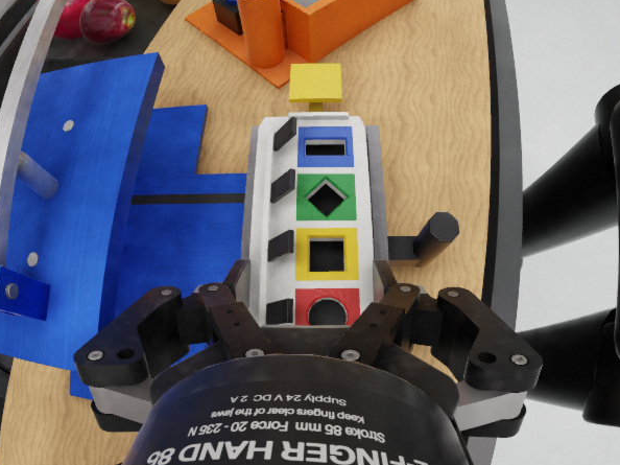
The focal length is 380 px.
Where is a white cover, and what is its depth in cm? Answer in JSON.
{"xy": [290, 303], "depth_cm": 16.3}
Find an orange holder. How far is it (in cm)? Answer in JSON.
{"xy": [264, 14], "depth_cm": 26.8}
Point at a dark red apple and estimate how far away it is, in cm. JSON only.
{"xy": [104, 26], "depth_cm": 42.7}
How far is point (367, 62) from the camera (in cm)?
33.5
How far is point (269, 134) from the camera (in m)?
0.21
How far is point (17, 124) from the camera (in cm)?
11.9
